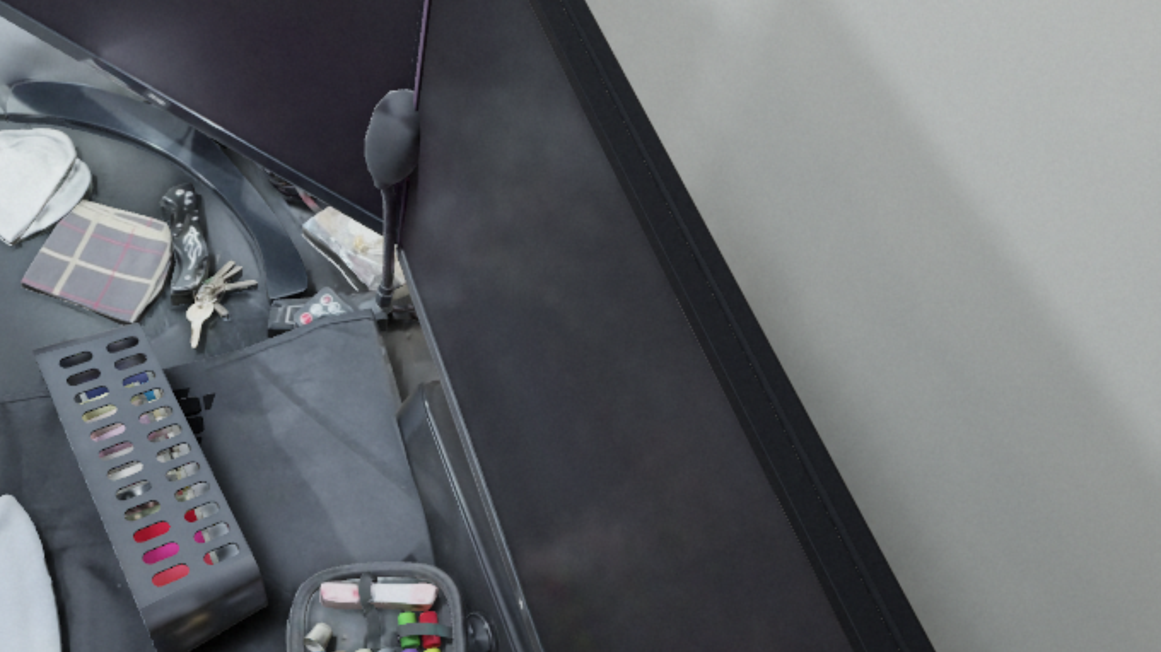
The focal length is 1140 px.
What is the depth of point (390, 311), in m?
1.014
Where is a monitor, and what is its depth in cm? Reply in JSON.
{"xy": [685, 536], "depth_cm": 51.1}
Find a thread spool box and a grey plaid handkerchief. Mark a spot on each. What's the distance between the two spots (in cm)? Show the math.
Thread spool box: at (234, 599), depth ≈ 77.2 cm
Grey plaid handkerchief: at (123, 289), depth ≈ 98.6 cm
Difference across the image ≈ 26.1 cm
Depth difference = 98.6 - 77.2 = 21.4 cm
Straight-line distance = sqrt(difference across the image^2 + depth difference^2) = sqrt(26.1^2 + 21.4^2) = 33.8 cm
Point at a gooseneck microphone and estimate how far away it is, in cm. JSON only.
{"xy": [396, 137], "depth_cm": 81.3}
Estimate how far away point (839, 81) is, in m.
0.773
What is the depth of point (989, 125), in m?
0.651
